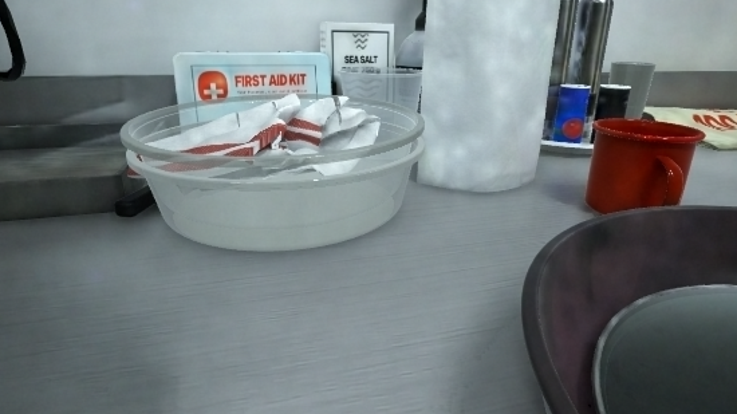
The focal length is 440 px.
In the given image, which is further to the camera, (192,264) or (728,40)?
(728,40)

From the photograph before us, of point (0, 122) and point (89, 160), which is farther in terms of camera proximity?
point (0, 122)

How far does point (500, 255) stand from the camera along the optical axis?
0.332 meters

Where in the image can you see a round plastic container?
(283, 205)

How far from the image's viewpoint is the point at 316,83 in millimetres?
600

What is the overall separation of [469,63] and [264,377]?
334 mm

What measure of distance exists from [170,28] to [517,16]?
1.556 feet

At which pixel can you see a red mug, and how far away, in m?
(638, 161), 0.367 m

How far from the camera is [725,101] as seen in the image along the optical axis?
914 mm

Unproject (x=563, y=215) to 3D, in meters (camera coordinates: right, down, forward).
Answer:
(0.185, 0.007, 0.406)

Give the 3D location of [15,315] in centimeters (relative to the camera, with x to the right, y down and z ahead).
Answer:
(-20.3, 6.2, 26.4)

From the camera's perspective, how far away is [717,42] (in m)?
0.876

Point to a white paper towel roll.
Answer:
(468,0)

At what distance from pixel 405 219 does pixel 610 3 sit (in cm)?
51.2

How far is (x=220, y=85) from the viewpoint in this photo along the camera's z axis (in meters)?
0.566

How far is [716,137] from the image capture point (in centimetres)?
69.2

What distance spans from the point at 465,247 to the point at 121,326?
23.7 cm

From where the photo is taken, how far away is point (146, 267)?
0.316 m

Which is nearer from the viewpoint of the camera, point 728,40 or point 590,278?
point 590,278

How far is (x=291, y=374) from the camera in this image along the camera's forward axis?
0.218m
